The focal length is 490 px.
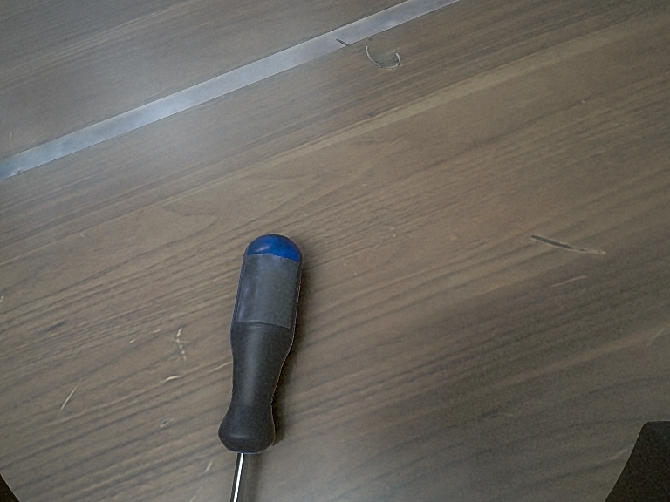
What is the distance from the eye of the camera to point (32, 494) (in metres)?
0.27

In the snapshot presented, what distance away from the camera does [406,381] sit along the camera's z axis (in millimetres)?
259

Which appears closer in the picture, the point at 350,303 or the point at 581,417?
the point at 581,417

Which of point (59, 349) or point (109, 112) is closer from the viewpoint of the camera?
point (59, 349)

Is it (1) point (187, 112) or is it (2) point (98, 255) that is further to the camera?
(1) point (187, 112)

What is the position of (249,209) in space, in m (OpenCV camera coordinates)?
(-0.055, -0.026, 0.314)

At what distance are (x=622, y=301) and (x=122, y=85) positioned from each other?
0.36 metres

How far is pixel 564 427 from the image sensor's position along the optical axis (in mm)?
238

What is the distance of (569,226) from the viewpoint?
0.27m

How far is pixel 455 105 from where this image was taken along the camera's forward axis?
316 mm

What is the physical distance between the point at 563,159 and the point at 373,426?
0.19 m

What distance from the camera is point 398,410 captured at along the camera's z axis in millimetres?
254

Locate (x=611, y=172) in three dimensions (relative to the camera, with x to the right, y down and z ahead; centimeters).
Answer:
(15.7, -4.4, 28.2)

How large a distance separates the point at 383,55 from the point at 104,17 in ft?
0.78

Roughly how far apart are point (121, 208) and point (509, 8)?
29.6 centimetres

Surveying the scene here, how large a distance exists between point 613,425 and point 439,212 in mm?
139

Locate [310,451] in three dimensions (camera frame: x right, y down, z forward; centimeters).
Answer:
(-1.3, 10.3, 25.5)

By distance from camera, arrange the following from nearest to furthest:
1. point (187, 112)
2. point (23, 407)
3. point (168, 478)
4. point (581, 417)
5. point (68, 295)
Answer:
point (581, 417) < point (168, 478) < point (23, 407) < point (68, 295) < point (187, 112)

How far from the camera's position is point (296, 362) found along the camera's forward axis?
273mm

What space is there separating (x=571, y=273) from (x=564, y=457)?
9.3cm

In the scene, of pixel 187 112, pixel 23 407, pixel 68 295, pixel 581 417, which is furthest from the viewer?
pixel 187 112

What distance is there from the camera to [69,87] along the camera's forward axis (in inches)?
15.06

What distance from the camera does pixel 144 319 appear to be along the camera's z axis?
299mm
